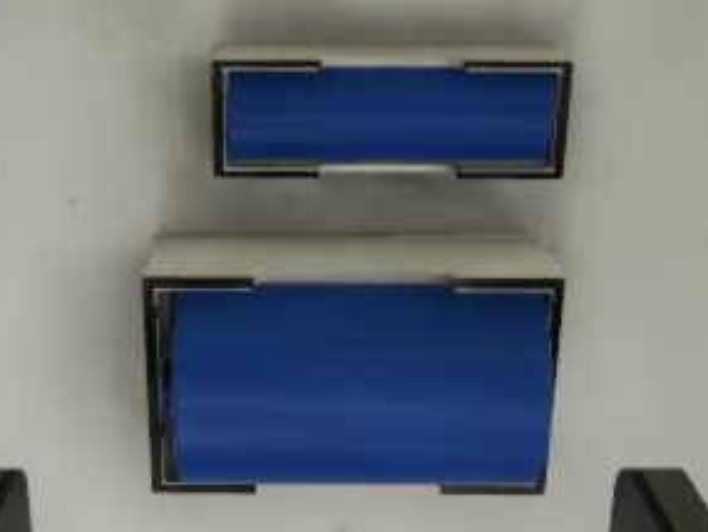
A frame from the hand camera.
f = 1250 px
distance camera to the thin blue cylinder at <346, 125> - 19 centimeters.
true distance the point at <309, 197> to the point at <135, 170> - 3 centimeters.
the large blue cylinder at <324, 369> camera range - 19 centimeters.
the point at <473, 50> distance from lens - 20 centimeters.
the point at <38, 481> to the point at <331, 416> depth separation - 4 centimeters.
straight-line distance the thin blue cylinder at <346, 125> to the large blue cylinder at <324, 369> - 4 centimeters.
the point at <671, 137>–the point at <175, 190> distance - 8 centimeters.
